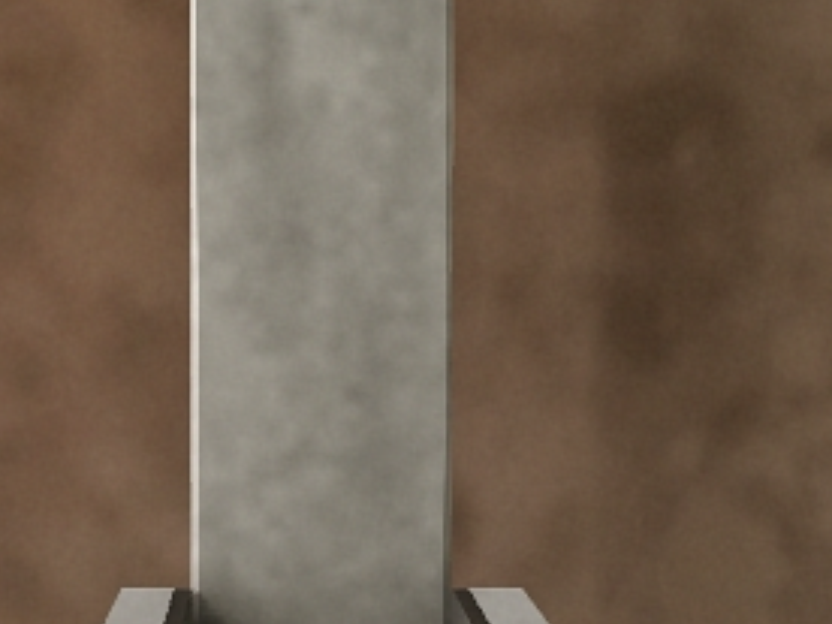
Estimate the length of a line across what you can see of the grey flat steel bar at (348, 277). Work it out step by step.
True size ≈ 2.5 cm
Edges: (189, 277), (452, 277)
Apparent size = 452 - 189 = 263 px
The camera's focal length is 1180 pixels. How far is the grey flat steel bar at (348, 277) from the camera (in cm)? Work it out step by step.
Depth = focal length * true size / apparent size = 1180 * 2.5 / 263 = 11.2 cm
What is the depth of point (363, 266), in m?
0.111
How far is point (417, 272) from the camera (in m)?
0.111
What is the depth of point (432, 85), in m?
0.110
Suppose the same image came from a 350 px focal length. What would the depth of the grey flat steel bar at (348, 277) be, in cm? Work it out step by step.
Depth = focal length * true size / apparent size = 350 * 2.5 / 263 = 3.3 cm
